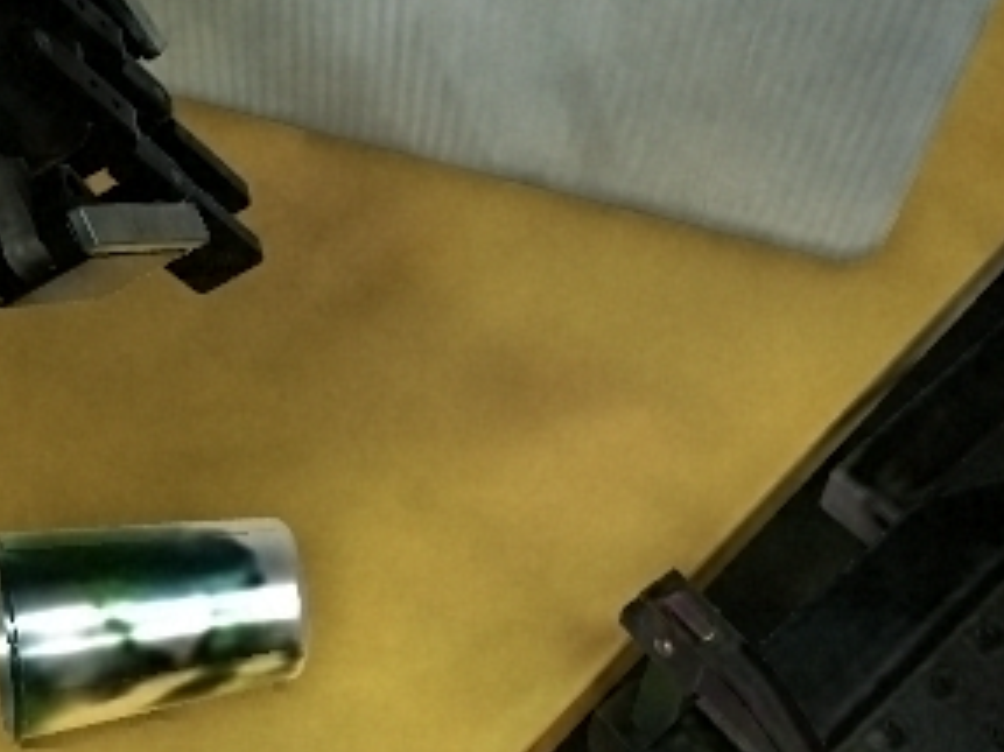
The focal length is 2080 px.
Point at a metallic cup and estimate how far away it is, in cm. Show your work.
Pixel: (159, 648)
Opposite edges: (139, 525), (159, 709)
Span in the image = √((159 - 139)² + (709 - 525)²) = 185 px
Actual span ≈ 5.6 cm
Distance from the camera = focal length × actual span / span in the image = 2080 × 5.6 / 185 = 63.0 cm
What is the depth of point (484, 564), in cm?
70.8
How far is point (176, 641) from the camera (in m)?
0.623
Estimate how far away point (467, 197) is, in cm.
81.0
